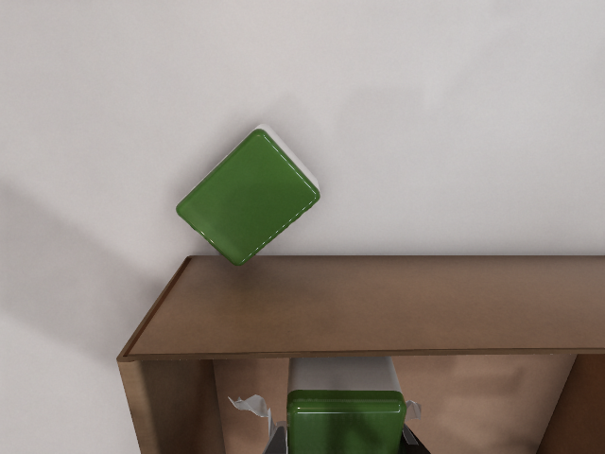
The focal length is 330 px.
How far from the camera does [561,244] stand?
14.9 centimetres

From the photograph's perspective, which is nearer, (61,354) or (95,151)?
(95,151)

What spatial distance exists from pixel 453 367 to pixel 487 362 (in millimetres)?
18

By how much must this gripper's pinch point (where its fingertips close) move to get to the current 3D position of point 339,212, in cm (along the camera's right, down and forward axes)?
(0.4, -7.1, 3.4)

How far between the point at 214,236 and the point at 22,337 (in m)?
0.127

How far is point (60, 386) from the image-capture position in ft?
0.575

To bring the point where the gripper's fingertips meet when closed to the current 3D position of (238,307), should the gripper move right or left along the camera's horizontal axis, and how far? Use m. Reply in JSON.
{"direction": "left", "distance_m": 0.033}

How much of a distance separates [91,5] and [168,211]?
2.97 inches

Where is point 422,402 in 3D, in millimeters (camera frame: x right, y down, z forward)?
(67, 98, 182)

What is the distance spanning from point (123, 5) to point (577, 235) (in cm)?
20.4

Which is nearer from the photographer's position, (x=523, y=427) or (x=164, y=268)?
(x=164, y=268)

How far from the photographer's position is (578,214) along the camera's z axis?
0.469 ft

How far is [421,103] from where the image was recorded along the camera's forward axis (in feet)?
0.407

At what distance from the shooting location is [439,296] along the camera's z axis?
0.378ft

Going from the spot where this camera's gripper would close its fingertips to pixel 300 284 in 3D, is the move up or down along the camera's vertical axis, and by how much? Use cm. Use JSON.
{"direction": "up", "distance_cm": 4.3}

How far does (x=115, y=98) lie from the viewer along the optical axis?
0.121 meters

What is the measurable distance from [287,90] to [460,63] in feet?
0.210

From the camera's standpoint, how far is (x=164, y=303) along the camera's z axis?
111 mm

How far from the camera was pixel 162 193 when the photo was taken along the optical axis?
13.6 centimetres

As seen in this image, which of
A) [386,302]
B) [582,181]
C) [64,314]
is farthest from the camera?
[64,314]

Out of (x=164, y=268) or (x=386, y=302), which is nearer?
(x=386, y=302)

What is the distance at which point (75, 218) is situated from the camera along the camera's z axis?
0.139 metres

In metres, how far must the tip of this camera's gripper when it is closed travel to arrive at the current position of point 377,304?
0.041

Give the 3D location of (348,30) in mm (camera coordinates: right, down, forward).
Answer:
(16, -69, 115)

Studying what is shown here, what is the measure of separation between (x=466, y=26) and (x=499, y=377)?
0.171m

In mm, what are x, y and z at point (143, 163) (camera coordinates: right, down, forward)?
(-64, -26, 131)

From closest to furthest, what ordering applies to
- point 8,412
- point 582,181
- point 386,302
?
point 386,302
point 582,181
point 8,412
